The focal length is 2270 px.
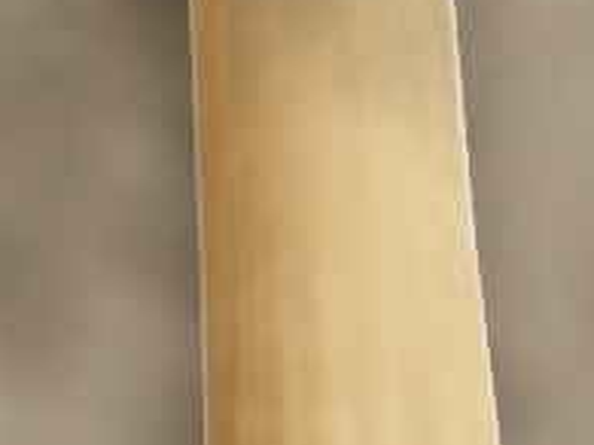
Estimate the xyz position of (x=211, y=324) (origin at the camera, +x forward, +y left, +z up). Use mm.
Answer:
(205, 8, -9)

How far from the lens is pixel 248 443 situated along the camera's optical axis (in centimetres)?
19.6

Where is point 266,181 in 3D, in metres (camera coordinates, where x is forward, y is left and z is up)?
(0.204, 0.003, 0.004)

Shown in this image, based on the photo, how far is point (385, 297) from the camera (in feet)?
0.650

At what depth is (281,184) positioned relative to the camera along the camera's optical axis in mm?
203

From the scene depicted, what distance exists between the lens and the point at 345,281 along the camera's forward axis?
0.198m

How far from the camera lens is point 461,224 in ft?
0.682

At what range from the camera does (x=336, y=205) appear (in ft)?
0.660

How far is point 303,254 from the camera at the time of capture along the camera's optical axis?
0.656ft

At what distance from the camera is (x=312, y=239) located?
0.200m

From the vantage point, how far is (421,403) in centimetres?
19.5
